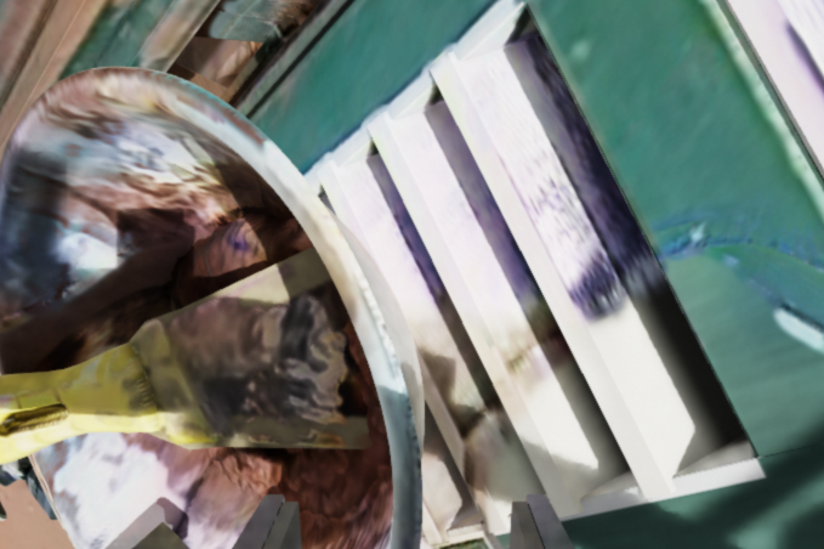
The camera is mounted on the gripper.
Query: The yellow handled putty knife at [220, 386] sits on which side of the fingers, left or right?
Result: left
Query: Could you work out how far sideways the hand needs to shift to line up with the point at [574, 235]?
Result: right 7.3 centimetres
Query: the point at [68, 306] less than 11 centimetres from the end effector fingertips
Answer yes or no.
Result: no
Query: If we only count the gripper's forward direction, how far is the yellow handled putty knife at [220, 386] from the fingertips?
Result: 9.8 centimetres
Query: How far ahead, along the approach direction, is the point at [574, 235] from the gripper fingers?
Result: 13.6 centimetres
